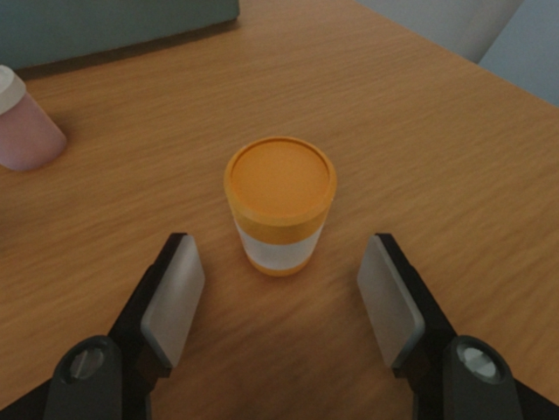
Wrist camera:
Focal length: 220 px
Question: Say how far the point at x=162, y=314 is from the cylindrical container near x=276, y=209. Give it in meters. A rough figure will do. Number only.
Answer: 0.05

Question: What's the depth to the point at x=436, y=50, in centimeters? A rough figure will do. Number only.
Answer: 27

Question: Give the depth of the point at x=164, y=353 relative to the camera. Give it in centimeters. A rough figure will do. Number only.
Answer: 7

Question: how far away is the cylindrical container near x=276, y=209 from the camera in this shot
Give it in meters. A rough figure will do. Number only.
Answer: 0.08

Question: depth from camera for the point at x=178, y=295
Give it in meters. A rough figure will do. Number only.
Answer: 0.08

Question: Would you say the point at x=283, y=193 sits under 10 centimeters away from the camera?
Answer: Yes.

